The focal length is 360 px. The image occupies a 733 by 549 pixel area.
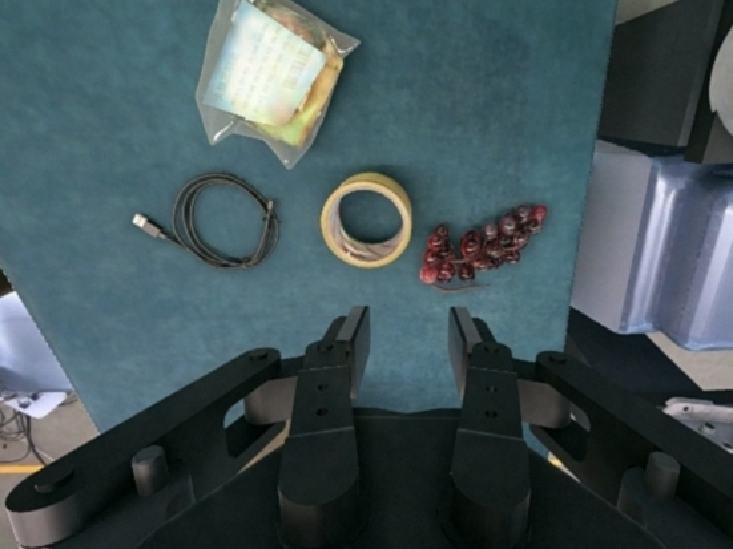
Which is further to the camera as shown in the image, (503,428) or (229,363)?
(229,363)

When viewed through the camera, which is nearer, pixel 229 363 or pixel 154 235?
pixel 229 363

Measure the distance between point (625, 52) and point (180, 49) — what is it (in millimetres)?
522

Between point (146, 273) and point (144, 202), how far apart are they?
92 millimetres

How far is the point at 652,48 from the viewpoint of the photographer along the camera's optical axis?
1.199ft

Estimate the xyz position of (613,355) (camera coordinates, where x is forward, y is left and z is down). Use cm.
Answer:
(57.0, -43.5, 14.1)

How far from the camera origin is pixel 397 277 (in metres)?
0.441

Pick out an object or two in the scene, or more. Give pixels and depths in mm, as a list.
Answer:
- dark red grapes (446, 273): 382 mm
- yellow tape (337, 235): 391 mm
- clear bag (273, 69): 317 mm
- black cable (139, 219): 444 mm

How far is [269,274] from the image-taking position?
18.19 inches

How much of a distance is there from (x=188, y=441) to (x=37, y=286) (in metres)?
0.565

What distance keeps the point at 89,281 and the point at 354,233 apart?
34.4cm

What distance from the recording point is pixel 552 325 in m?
0.442

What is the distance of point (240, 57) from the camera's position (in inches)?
12.55

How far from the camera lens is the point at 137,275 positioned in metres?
0.486

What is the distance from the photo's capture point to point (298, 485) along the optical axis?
0.055 meters

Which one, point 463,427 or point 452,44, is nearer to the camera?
point 463,427

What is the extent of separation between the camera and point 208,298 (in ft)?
1.602

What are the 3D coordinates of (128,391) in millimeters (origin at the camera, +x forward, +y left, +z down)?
(577, 341, 171)
